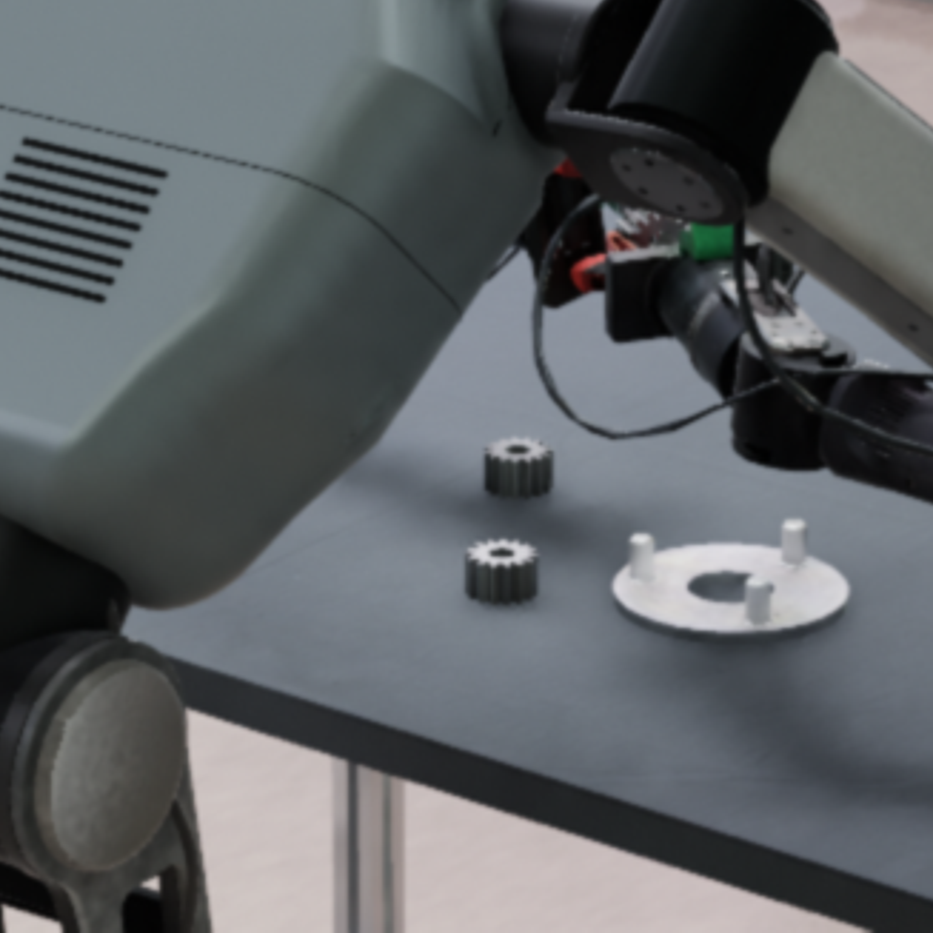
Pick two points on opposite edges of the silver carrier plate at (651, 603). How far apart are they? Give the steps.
True size ≈ 13.8 cm
Edges: (613, 596), (841, 575)
Apparent size = √((841 − 613)² + (596 − 575)²) = 229 px
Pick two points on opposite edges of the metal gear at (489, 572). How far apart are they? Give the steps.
True size ≈ 4.2 cm
Edges: (465, 572), (536, 572)
Apparent size = 536 − 465 = 71 px
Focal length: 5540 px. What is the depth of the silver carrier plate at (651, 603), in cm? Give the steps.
Distance = focal length × true size / apparent size = 5540 × 13.8 / 229 = 333.9 cm
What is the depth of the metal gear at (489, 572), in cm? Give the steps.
Distance = focal length × true size / apparent size = 5540 × 4.2 / 71 = 327.7 cm
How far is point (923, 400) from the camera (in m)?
2.962
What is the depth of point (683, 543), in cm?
332.3
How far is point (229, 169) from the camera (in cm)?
268.8
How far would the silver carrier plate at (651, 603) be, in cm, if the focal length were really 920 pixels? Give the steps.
Distance = focal length × true size / apparent size = 920 × 13.8 / 229 = 55.4 cm
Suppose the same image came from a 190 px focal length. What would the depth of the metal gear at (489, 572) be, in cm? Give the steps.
Distance = focal length × true size / apparent size = 190 × 4.2 / 71 = 11.2 cm
